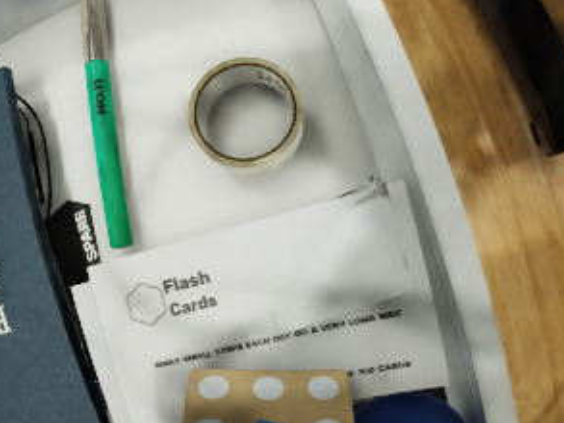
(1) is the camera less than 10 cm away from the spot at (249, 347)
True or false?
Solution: false
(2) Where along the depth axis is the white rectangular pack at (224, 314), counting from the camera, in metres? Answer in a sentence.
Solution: The white rectangular pack at (224, 314) appears at a camera distance of 0.181 m.
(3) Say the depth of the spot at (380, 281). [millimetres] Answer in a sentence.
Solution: The depth of the spot at (380, 281) is 166 mm.
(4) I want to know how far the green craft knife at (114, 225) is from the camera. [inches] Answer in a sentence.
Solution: The green craft knife at (114, 225) sits 8.1 in from the camera.
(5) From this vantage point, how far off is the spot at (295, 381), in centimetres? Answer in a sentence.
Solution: The distance between the lens and the spot at (295, 381) is 15.6 cm.
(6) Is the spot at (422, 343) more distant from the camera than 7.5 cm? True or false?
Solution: true
